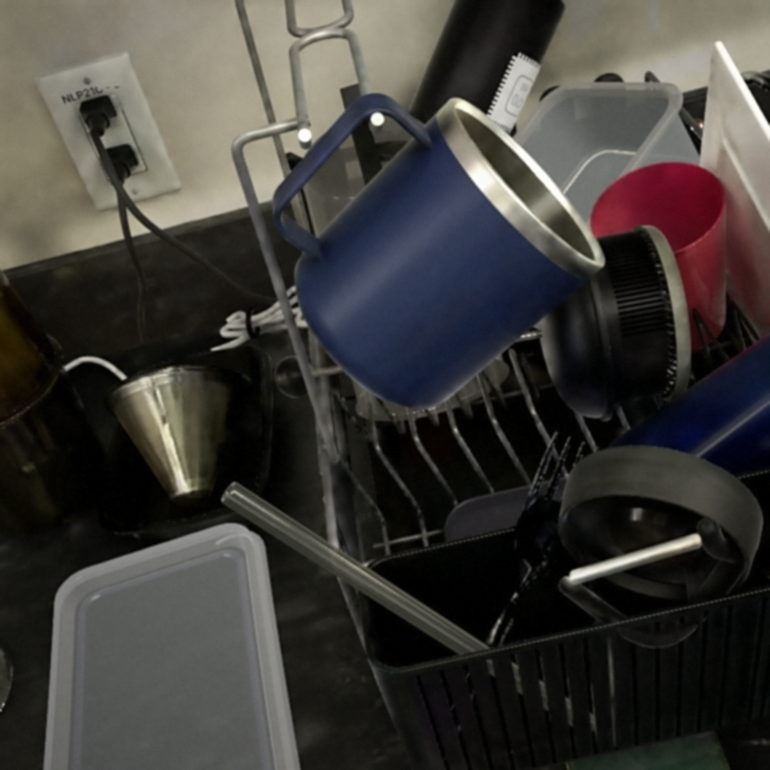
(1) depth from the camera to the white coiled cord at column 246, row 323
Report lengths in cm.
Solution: 81.9
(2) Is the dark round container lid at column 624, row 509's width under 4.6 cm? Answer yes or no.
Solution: No
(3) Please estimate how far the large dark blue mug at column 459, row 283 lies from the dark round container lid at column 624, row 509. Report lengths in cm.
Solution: 11.7
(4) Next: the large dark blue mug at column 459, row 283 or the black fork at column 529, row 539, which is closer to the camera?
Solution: large dark blue mug
